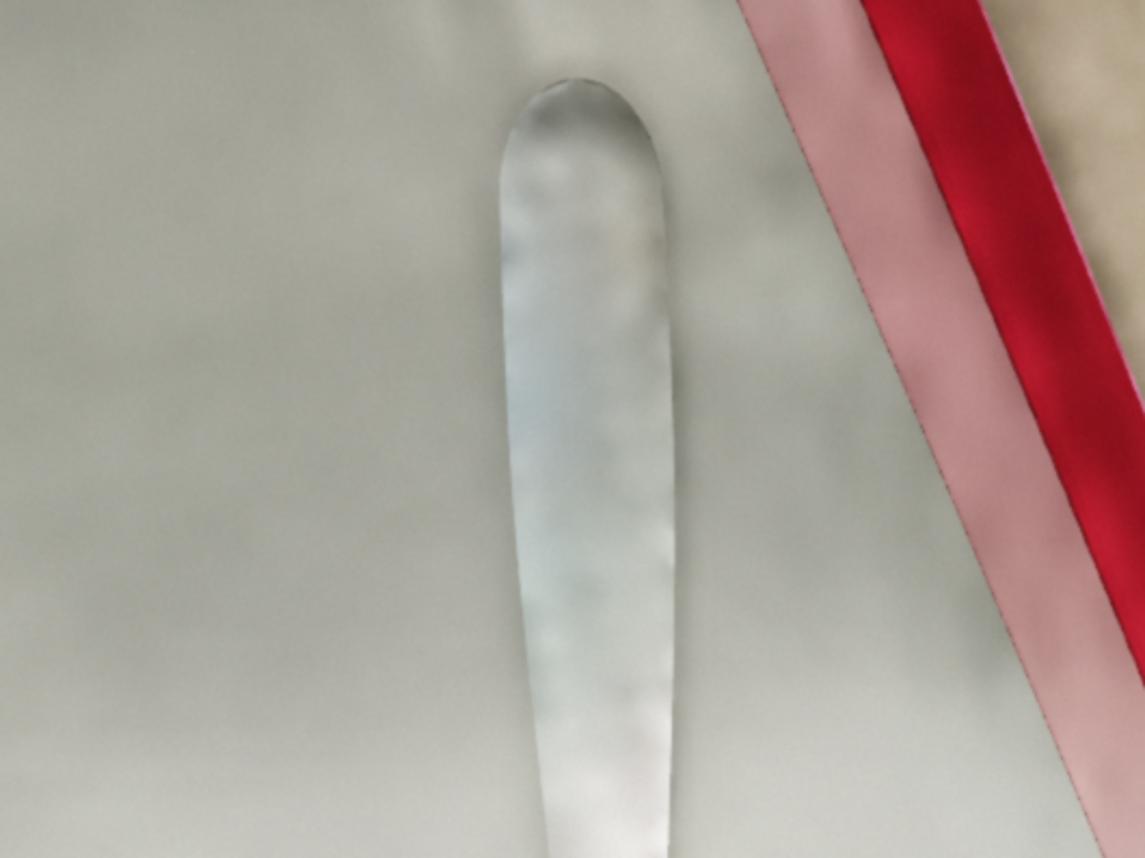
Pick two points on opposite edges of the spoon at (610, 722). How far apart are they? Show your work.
Physical span ≈ 1.1 cm
Opposite edges: (536, 725), (671, 720)
Span in pixels = √((671 − 536)² + (725 − 720)²) = 135 px
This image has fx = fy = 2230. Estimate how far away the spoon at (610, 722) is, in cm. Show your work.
Depth = focal length × physical span ÷ span in pixels = 2230 × 1.1 ÷ 135 = 18.2 cm
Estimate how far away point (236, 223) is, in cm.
17.4
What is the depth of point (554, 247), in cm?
17.2
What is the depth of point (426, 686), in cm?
18.3
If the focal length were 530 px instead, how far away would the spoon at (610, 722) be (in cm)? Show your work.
Depth = focal length × physical span ÷ span in pixels = 530 × 1.1 ÷ 135 = 4.3 cm
